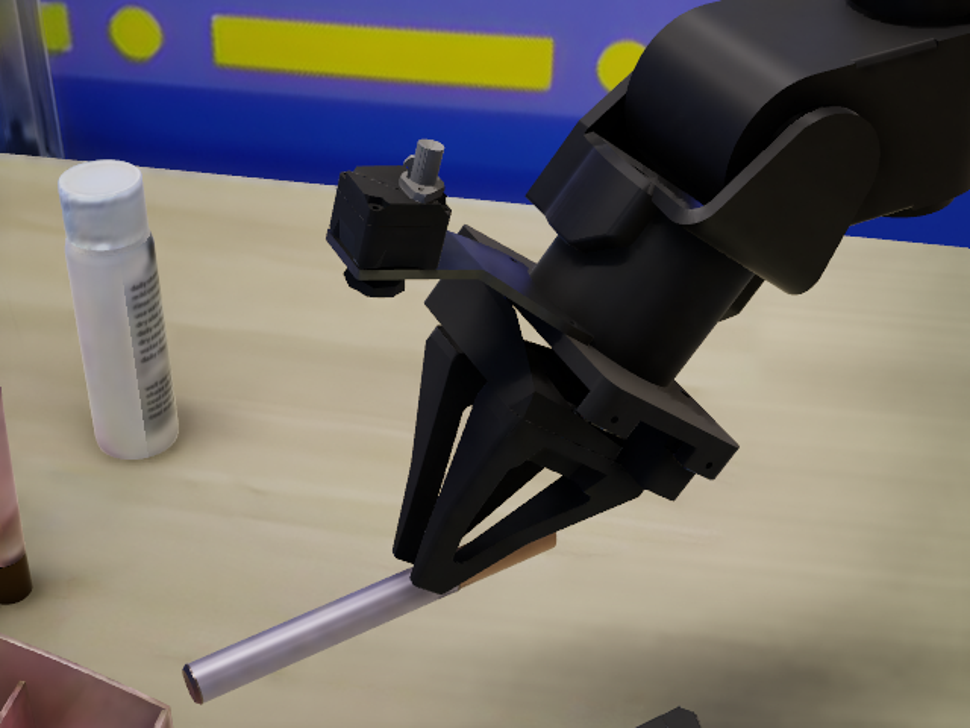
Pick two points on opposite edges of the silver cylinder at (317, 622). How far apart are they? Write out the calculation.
True size: about 1.3 cm
Opposite edges: (311, 609), (328, 648)
Apparent size = sqrt((328 - 311)^2 + (648 - 609)^2) = 43 px
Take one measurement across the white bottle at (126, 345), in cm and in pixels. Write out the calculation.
True size: about 3.9 cm
Opposite edges: (81, 351), (167, 340)
Apparent size = sqrt((167 - 81)^2 + (351 - 340)^2) = 87 px
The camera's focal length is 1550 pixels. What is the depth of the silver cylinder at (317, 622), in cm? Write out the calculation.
Distance = focal length * true size / apparent size = 1550 * 1.3 / 43 = 46.9 cm
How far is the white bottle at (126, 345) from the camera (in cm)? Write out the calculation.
Distance = focal length * true size / apparent size = 1550 * 3.9 / 87 = 69.5 cm
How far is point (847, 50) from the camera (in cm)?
44.9
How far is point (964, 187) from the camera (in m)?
0.492
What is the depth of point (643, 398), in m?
0.447
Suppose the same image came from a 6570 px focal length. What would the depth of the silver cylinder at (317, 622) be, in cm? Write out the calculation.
Distance = focal length * true size / apparent size = 6570 * 1.3 / 43 = 198.6 cm
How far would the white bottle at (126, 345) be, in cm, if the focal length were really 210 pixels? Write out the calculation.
Distance = focal length * true size / apparent size = 210 * 3.9 / 87 = 9.4 cm
